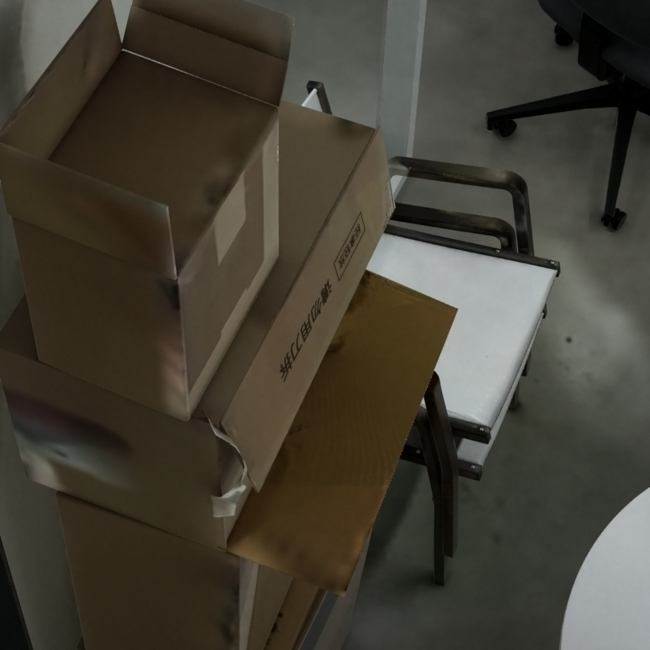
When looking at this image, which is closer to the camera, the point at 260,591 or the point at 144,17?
the point at 144,17

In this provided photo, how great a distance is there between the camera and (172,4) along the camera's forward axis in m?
2.01

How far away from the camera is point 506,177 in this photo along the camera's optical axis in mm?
3404

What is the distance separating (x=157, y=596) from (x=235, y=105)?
0.88 m

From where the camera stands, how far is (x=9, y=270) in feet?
7.42

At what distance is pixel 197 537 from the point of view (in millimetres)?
2364

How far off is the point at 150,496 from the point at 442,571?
59.63 inches

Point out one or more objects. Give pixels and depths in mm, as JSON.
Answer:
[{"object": "carton", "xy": [148, 286], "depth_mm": 1893}, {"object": "office chair", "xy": [626, 33], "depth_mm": 3913}]

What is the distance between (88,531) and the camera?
2469mm

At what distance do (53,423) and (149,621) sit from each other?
51.7 cm

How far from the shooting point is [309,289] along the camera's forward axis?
2.25 metres

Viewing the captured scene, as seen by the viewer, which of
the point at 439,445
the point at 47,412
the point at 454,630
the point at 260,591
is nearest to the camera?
the point at 47,412

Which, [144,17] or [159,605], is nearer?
[144,17]

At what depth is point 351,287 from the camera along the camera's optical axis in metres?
2.39

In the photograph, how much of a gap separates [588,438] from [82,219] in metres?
2.35

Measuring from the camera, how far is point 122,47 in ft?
6.71

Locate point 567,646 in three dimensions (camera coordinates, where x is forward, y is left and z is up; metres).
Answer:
(2.897, -0.408, -0.541)

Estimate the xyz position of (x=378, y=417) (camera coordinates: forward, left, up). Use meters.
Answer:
(2.493, -0.077, -0.135)
